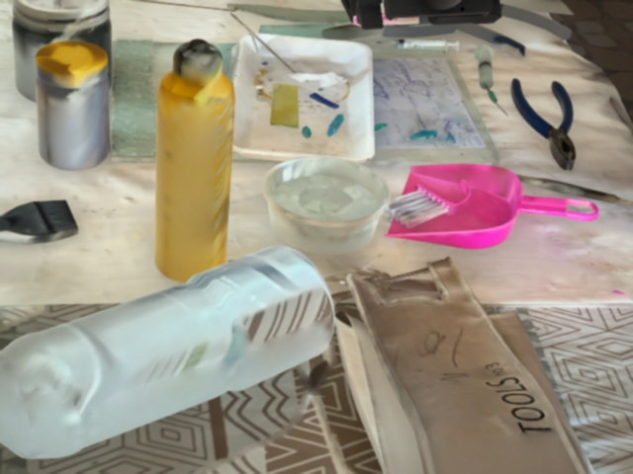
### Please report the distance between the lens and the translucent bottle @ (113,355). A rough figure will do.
0.85 m.

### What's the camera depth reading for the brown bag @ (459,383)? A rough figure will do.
0.91 m.

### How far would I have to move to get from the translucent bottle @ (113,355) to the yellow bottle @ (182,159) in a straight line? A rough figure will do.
0.21 m.

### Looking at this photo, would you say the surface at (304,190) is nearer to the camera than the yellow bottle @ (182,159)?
No.

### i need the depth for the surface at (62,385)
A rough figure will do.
0.83 m.

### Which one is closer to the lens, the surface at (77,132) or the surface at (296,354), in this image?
The surface at (296,354).

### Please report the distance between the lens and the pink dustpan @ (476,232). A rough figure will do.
1.13 m.

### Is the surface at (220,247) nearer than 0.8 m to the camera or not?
No.

